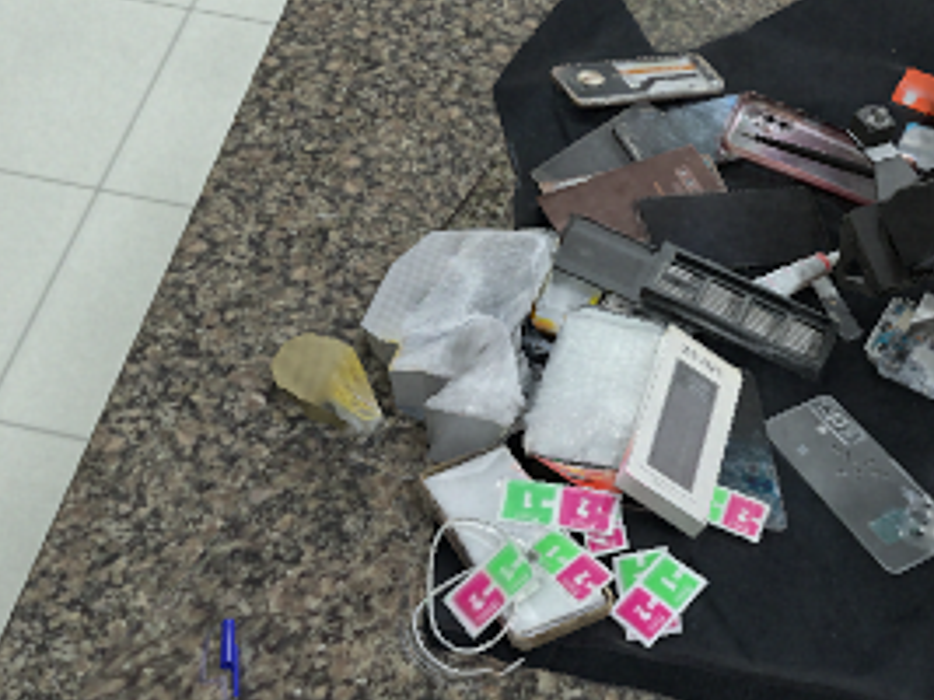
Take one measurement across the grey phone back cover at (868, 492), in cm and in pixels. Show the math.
True size ≈ 16.1 cm
Endpoints: (789, 409), (929, 556)
Size in pixels = √((929 - 789)² + (556 - 409)²) = 203 px
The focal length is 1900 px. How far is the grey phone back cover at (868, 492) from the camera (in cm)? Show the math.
Distance from the camera = focal length × true size / size in pixels = 1900 × 16.1 / 203 = 150.7 cm
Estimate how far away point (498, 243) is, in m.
1.54
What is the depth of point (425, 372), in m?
1.43
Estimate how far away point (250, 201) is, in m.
1.63
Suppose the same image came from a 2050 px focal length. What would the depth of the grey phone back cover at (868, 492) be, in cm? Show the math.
Distance from the camera = focal length × true size / size in pixels = 2050 × 16.1 / 203 = 162.6 cm
